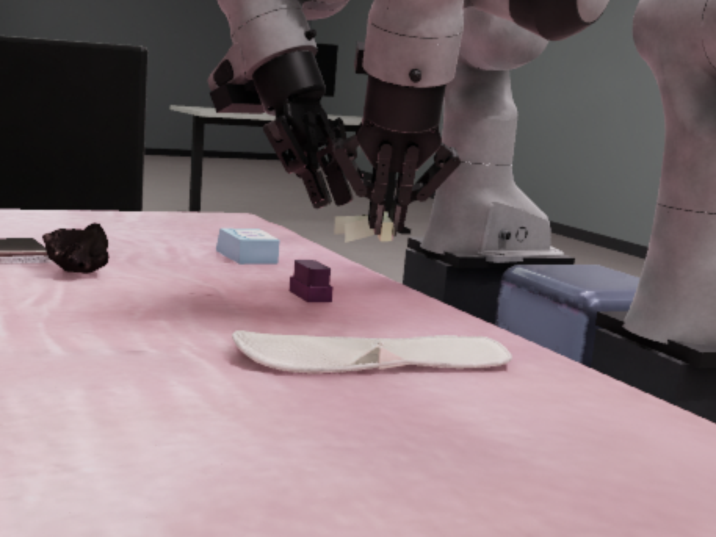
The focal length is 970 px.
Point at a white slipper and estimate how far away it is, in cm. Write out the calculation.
Position in the image: (270, 356)
Endpoints: (241, 350), (512, 356)
Span in pixels = √((512 - 241)² + (356 - 350)²) = 271 px
Physical span ≈ 26.3 cm
Depth = focal length × physical span / span in pixels = 970 × 26.3 / 271 = 94.1 cm
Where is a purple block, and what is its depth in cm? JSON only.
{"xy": [307, 284], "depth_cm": 113.6}
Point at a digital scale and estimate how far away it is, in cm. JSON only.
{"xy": [3, 248], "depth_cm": 124.1}
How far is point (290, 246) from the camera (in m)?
1.503
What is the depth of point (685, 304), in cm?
101.6
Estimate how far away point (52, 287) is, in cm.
111.6
